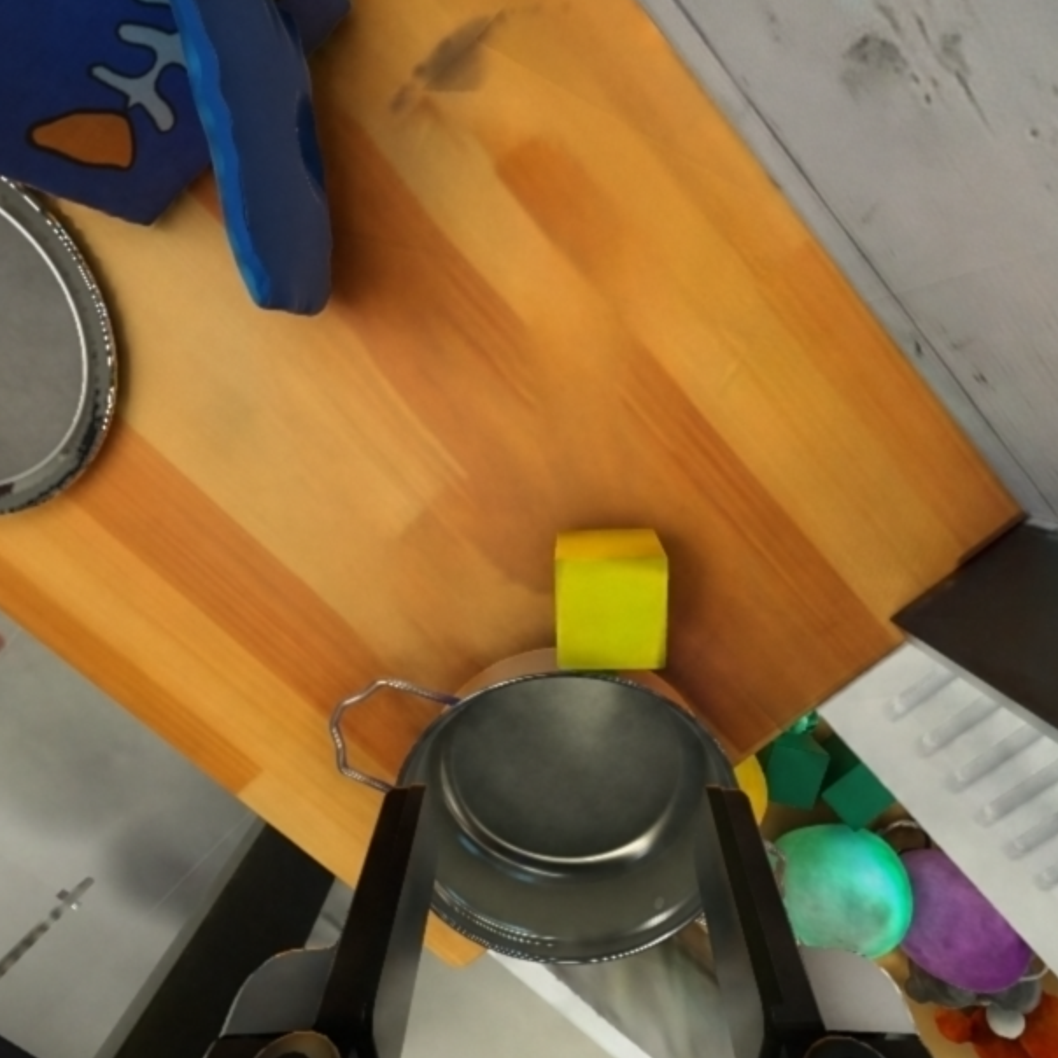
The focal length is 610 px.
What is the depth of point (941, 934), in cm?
28.3
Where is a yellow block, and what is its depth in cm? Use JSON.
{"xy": [598, 577], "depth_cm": 15.1}
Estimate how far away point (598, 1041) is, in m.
0.253
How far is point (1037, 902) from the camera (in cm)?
21.5
